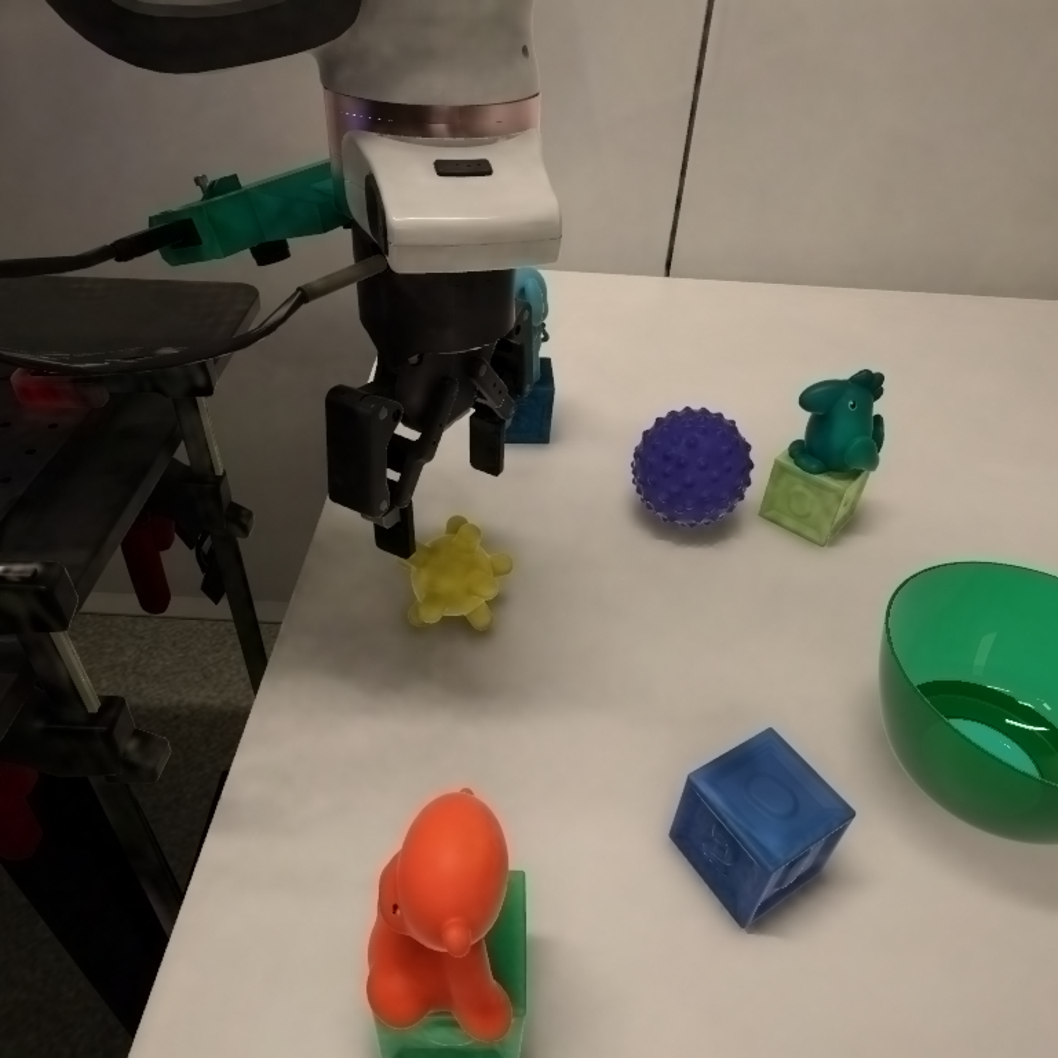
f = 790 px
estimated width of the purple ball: 3.2 inches
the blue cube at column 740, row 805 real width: 2.9 inches
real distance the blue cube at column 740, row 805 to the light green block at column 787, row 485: 11.3 inches
